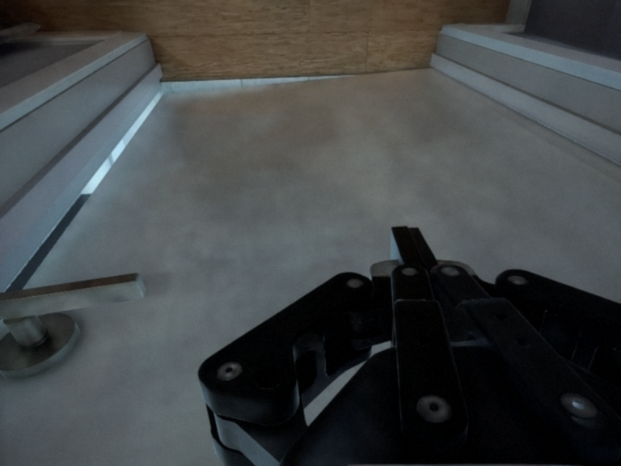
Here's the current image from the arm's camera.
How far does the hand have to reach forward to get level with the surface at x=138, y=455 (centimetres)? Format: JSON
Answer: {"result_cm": 2.7}
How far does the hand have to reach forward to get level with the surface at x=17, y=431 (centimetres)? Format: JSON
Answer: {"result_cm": 4.4}
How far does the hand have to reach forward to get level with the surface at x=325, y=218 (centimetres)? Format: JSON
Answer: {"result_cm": 31.9}
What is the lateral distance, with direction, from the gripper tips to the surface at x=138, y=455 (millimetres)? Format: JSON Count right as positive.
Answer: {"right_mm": -163}
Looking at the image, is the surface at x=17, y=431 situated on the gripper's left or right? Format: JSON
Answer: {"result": "left"}
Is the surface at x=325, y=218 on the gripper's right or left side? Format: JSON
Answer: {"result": "left"}
